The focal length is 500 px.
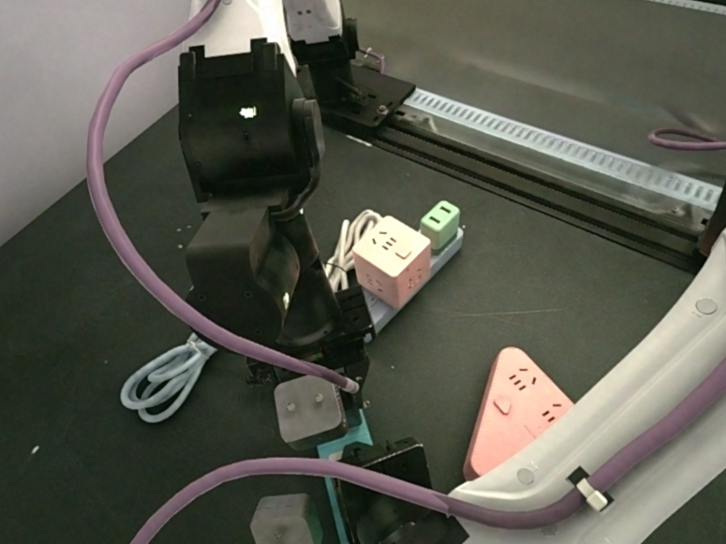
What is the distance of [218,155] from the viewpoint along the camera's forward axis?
30.0cm

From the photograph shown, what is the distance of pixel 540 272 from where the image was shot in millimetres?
571

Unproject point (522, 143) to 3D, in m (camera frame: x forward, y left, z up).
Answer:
(0.683, -0.212, 0.171)

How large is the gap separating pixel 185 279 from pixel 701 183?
63.4 cm

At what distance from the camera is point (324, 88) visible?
2.366 ft

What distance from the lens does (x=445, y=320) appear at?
0.551 metres

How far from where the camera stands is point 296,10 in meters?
0.560

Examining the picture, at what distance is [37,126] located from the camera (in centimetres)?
73.0

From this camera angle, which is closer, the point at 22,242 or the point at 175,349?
the point at 175,349

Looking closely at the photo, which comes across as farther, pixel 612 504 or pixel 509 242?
pixel 509 242

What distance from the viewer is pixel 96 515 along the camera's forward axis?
47.4 cm

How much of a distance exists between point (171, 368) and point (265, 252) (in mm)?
327

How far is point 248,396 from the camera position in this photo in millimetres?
527

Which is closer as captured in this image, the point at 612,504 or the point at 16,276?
the point at 612,504

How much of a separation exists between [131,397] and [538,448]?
17.97 inches

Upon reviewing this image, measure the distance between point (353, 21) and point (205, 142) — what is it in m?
0.435

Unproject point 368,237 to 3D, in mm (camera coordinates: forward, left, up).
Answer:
(516, -5, 35)
